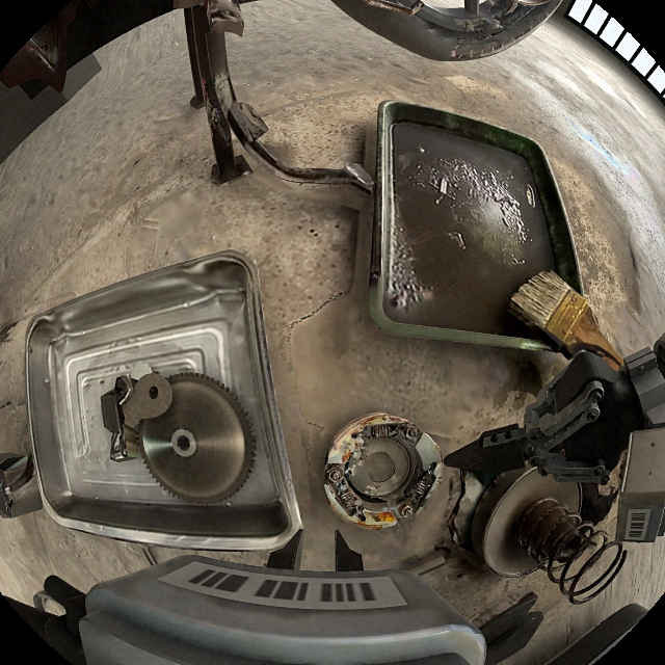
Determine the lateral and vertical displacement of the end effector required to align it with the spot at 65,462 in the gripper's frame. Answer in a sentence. To line the gripper up with the spot at 65,462 in its own frame, it should move 31.5 centimetres left and 3.8 centimetres down.
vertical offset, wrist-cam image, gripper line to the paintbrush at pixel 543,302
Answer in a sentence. The paintbrush is 14.8 centimetres up.
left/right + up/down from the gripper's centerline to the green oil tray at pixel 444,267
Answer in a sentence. Shift 11.3 centimetres right and 18.3 centimetres up.
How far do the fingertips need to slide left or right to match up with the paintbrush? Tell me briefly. Something like 20.8 centimetres right.
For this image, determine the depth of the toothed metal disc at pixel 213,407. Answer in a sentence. It's about 22.9 centimetres away.
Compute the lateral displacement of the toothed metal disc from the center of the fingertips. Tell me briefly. Probably 9.4 centimetres left.
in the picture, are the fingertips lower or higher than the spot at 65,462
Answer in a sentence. The fingertips are lower in the picture.
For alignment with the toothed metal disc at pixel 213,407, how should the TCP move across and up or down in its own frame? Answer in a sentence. The gripper should go 9.4 centimetres left and 5.6 centimetres up.
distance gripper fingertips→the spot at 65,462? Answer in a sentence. The gap is 32.8 centimetres.
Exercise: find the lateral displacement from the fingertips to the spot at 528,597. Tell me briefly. 23.4 centimetres right or so.
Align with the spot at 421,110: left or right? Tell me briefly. Right, that's it.
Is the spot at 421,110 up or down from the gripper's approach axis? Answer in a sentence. For pointing at the spot at 421,110, the required vertical shift in the gripper frame is up.
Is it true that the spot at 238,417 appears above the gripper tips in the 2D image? Yes.
